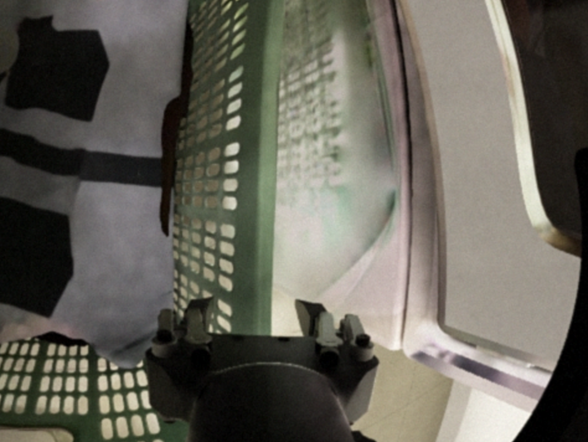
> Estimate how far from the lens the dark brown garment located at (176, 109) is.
0.330 m.
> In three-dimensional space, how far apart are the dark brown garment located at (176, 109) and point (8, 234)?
0.236 m.
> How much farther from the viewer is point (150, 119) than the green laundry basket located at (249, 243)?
0.108 m.
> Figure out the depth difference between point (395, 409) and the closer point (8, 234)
0.608 m.
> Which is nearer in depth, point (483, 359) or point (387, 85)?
Point (483, 359).
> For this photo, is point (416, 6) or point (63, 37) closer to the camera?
Point (416, 6).
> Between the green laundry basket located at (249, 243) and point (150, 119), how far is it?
0.215 m.
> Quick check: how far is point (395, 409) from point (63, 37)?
1.137 m.
